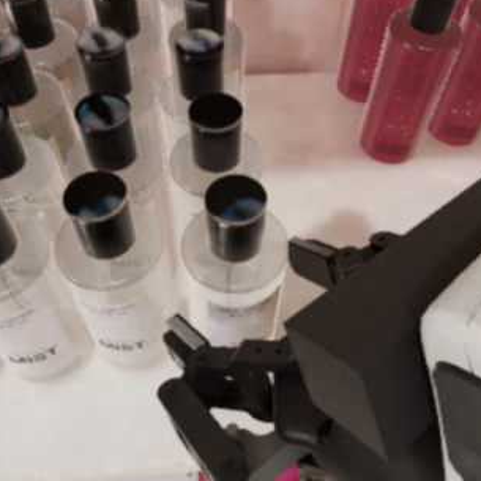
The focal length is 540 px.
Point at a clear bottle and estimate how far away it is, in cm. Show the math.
Position in the image: (123, 322)
Edges: (77, 306), (171, 277)
Apparent span = sqrt((171 - 77)^2 + (306 - 277)^2) = 98 px
True span ≈ 5.0 cm
Distance = focal length * true span / apparent span = 540 * 5.0 / 98 = 27.6 cm
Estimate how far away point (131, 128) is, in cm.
27.7
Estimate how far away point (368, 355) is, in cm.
10.3
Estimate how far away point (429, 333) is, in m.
0.099
